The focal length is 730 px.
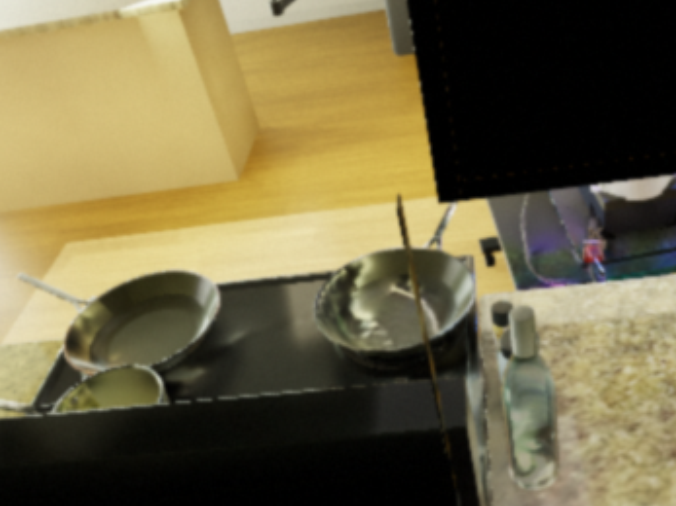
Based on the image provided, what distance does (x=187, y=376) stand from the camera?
1241mm

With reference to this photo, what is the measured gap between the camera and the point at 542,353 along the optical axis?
46.04 inches

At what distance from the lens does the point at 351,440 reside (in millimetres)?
685

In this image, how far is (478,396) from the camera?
1.047 m

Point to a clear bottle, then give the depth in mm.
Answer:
(526, 462), 926 mm

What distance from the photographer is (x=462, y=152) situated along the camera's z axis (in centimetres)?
47.8

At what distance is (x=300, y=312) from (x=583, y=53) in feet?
3.066

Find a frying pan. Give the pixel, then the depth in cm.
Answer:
(174, 312), 137.4 cm

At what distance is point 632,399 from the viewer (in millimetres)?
1048

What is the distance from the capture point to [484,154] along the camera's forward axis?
477mm

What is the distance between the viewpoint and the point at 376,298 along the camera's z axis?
1.274 m

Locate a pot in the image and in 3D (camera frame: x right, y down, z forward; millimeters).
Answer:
[96,386], at (-359, 203, 1119)

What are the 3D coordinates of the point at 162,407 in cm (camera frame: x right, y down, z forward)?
(-18.1, 16.3, 77.1)

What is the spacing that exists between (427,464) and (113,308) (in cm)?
85.8

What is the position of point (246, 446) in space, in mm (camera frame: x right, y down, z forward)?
(-88, 189, 707)
